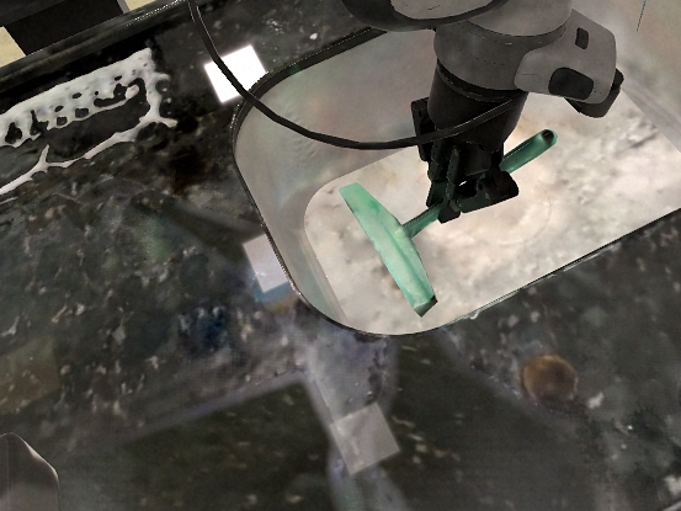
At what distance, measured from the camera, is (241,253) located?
0.524 m

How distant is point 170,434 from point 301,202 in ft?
1.060

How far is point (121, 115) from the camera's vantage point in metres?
0.614

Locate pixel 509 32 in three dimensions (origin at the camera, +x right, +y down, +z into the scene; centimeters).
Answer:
(11.0, -14.6, 43.5)

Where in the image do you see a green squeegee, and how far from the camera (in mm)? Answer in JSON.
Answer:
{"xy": [408, 275], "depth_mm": 626}

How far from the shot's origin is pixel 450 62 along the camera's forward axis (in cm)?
47.6

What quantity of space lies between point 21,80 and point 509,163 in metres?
0.480

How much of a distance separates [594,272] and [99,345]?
1.201ft

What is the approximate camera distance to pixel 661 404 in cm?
42.4

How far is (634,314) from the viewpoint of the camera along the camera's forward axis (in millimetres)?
454

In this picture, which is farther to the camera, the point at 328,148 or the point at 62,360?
the point at 328,148

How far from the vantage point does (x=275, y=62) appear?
61.6 centimetres

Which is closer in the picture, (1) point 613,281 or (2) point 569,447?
(2) point 569,447

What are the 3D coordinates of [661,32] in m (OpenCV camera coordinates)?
(0.328, -0.228, 0.680)

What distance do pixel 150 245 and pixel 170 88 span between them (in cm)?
16.8

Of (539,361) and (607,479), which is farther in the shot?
(539,361)

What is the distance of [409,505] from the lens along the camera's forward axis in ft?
1.376

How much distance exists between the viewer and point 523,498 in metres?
0.411
